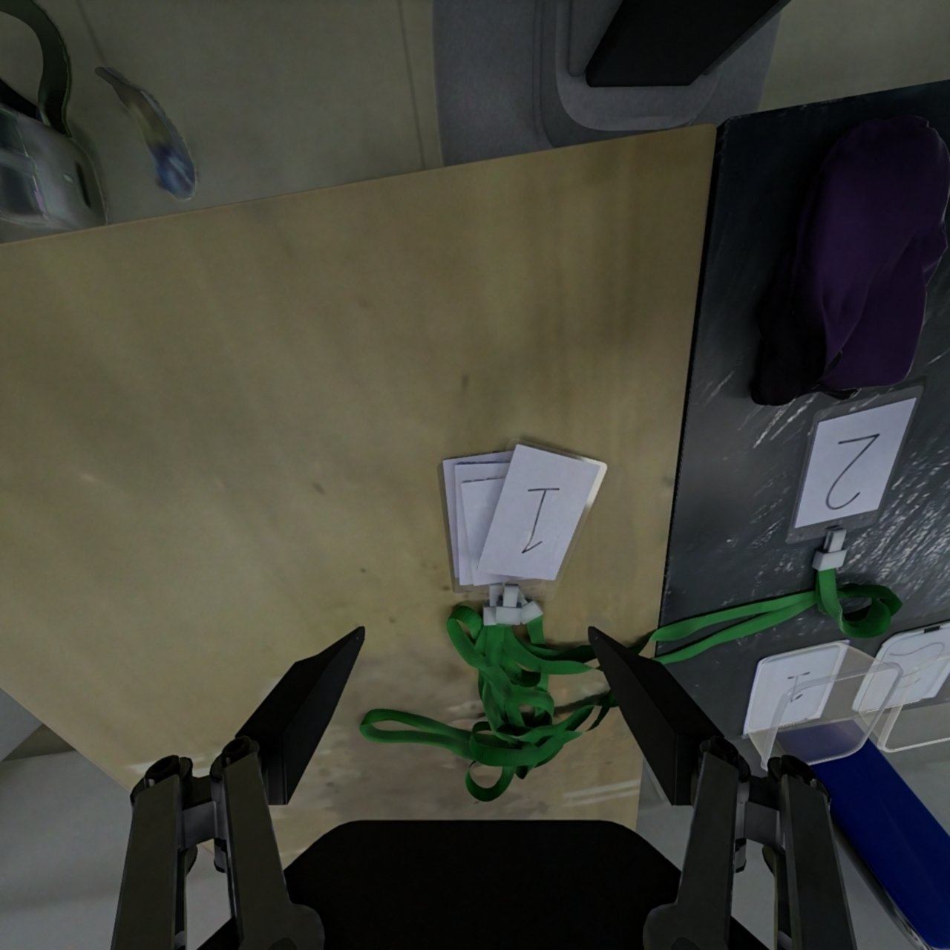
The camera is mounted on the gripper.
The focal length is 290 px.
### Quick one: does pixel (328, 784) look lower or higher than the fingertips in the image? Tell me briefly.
Pixel (328, 784) is lower in the image.

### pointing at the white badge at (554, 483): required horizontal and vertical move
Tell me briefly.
The move is 2.2 inches right and 2.5 inches up.

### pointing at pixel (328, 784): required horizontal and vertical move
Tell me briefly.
The move is 7.1 inches left and 12.4 inches down.

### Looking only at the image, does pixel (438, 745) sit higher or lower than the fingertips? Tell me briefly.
In the image, pixel (438, 745) appears lower than the fingertips.

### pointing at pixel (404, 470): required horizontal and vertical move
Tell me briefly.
The move is 2.0 inches left and 2.9 inches up.

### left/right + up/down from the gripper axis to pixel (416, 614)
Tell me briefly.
Shift 2.1 inches left and 2.2 inches down.

